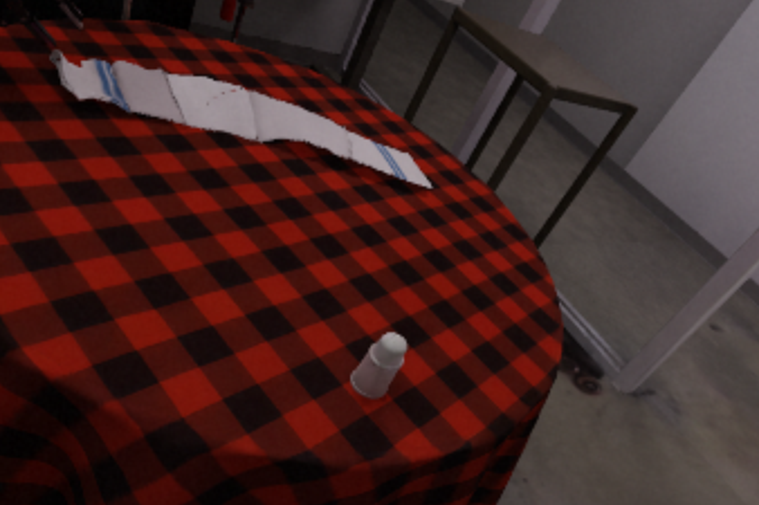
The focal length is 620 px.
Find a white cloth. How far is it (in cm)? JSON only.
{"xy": [133, 86], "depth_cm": 86.9}
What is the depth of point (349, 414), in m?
0.607
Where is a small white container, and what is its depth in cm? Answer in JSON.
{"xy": [391, 353], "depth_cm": 59.8}
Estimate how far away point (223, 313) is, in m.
0.636
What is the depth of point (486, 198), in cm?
113.4
